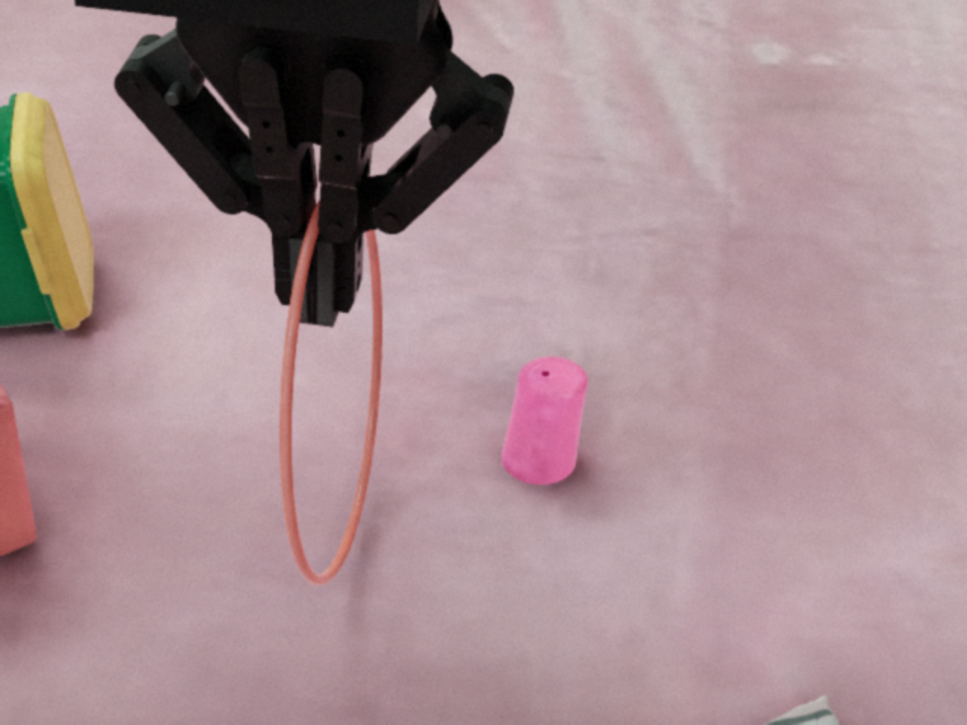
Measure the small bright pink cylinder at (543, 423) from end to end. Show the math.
True span ≈ 5.3 cm
Endpoints: (534, 484), (555, 356)
Span in pixels = sqrt((555 - 534)^2 + (484 - 356)^2) = 130 px
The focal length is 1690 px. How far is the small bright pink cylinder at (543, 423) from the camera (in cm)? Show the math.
Depth = focal length * true span / span in pixels = 1690 * 5.3 / 130 = 68.9 cm
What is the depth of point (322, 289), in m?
0.57
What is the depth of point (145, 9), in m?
0.43
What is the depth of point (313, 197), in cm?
56.3
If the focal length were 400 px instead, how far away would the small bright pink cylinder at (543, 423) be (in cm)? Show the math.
Depth = focal length * true span / span in pixels = 400 * 5.3 / 130 = 16.3 cm
